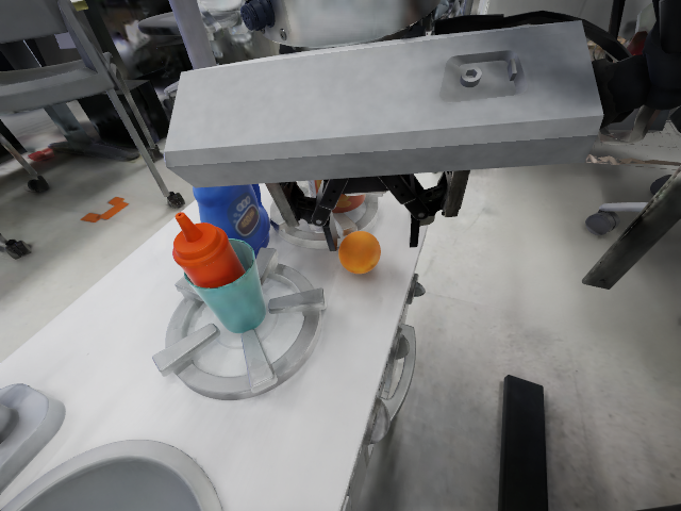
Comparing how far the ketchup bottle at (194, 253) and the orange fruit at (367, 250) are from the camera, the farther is the orange fruit.
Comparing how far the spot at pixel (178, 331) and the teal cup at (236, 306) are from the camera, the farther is the spot at pixel (178, 331).
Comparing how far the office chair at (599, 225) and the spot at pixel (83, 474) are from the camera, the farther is the office chair at (599, 225).
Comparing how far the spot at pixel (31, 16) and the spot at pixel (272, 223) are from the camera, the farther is the spot at pixel (31, 16).
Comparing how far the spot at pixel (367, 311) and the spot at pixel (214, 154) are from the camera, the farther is the spot at pixel (367, 311).
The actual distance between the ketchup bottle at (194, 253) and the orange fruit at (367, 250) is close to 15 centimeters.
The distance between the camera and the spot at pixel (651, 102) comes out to 8 centimeters.
